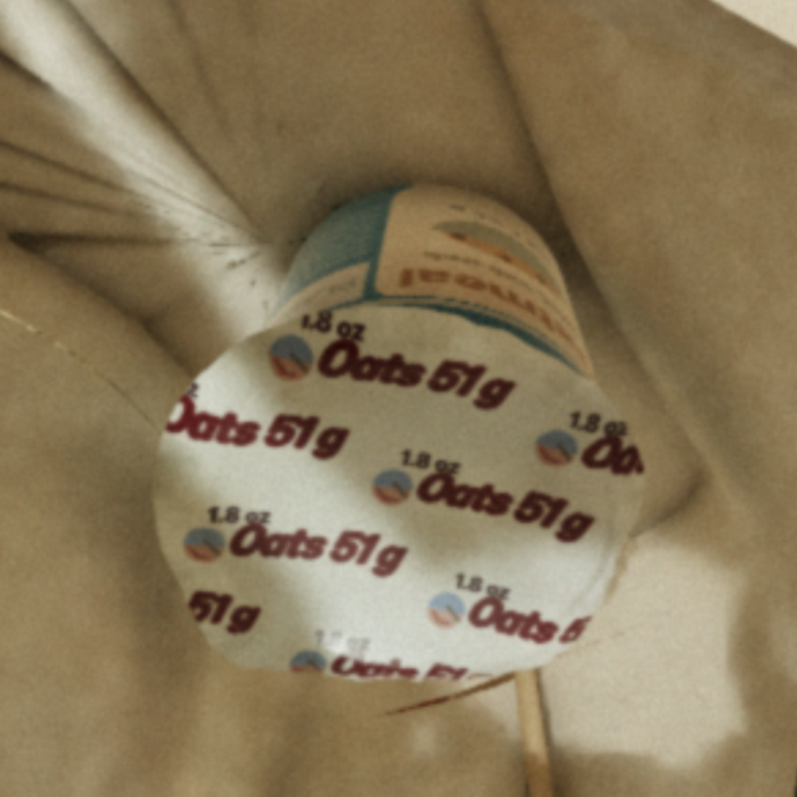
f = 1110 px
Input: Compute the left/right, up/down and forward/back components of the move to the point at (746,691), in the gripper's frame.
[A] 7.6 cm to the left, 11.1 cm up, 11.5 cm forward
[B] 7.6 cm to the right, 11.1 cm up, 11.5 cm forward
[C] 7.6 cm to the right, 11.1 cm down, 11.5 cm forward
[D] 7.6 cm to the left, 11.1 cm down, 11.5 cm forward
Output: [C] 7.6 cm to the right, 11.1 cm down, 11.5 cm forward
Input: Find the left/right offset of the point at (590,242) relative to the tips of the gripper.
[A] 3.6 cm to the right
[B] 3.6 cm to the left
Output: [A] 3.6 cm to the right
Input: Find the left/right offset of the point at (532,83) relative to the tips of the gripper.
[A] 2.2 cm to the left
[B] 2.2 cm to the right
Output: [B] 2.2 cm to the right
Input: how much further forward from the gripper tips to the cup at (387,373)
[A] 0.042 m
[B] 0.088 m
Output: [B] 0.088 m
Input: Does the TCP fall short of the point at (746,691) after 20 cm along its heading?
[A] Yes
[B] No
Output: [B] No
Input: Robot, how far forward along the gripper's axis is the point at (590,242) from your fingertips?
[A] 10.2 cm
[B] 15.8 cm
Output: [B] 15.8 cm
